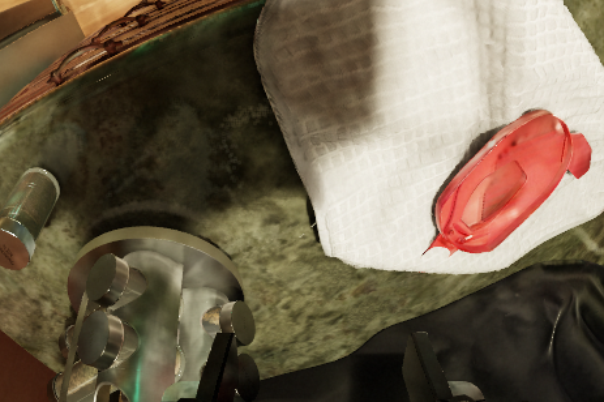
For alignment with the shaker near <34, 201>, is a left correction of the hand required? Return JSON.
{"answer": true}
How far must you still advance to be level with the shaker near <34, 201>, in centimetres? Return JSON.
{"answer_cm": 12.6}
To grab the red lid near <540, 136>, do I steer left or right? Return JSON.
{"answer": "right"}
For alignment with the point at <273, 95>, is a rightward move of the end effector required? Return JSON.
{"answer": false}
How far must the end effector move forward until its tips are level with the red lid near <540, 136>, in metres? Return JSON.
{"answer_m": 0.213}
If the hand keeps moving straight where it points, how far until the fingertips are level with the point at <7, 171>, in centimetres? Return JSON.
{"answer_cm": 15.7}
